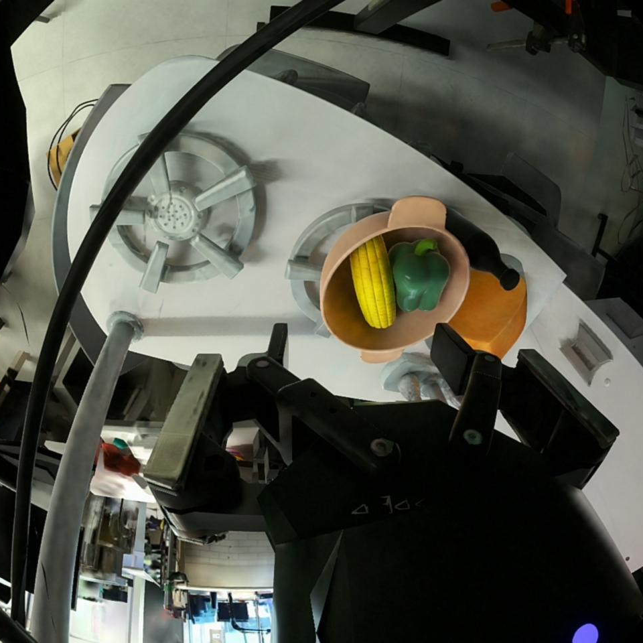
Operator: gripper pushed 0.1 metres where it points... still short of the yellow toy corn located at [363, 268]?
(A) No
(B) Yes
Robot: A
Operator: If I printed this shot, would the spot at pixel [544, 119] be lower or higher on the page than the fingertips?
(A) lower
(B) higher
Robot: B
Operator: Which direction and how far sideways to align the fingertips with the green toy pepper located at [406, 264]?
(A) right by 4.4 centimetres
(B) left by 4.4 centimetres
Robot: A
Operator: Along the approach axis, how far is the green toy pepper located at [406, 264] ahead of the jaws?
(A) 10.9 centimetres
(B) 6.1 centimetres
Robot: B
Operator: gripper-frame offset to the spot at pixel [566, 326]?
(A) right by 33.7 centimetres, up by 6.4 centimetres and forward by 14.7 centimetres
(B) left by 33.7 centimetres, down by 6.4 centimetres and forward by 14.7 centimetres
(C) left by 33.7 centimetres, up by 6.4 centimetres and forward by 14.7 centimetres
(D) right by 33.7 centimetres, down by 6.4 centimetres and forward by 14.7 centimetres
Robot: D
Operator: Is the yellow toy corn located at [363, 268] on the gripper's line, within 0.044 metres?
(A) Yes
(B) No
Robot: A
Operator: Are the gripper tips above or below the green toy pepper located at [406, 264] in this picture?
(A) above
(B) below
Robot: B
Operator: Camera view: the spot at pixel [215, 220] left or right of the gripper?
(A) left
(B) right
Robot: A
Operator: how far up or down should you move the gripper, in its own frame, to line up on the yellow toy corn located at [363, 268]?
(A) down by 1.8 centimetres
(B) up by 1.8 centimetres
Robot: B
